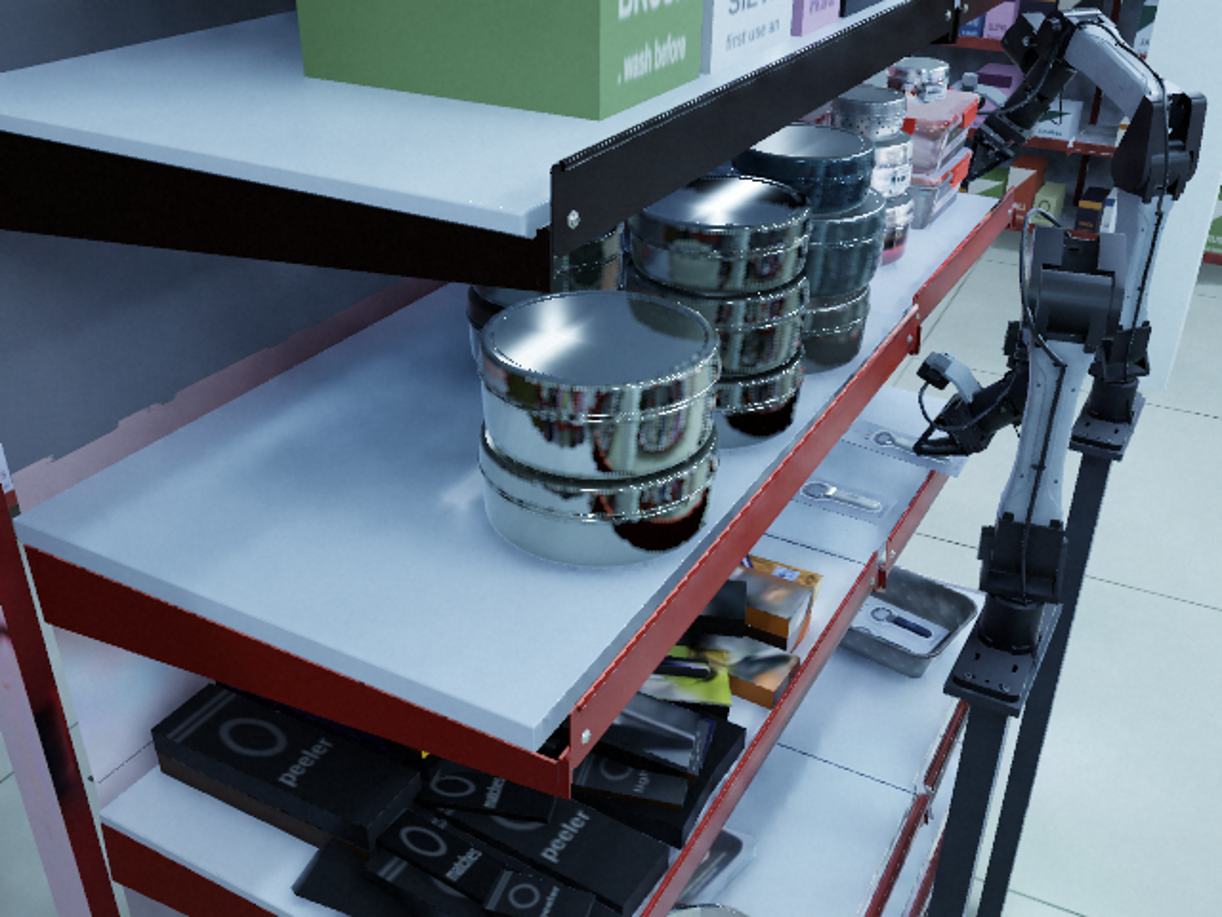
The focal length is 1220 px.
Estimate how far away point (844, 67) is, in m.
0.936
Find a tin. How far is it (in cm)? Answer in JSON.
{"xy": [625, 352], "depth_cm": 88.4}
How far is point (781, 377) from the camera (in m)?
1.052
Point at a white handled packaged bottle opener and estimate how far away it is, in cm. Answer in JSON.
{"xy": [894, 438], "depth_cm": 166.2}
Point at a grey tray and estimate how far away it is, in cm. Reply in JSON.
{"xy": [953, 610], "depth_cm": 191.8}
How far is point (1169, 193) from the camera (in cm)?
165.9
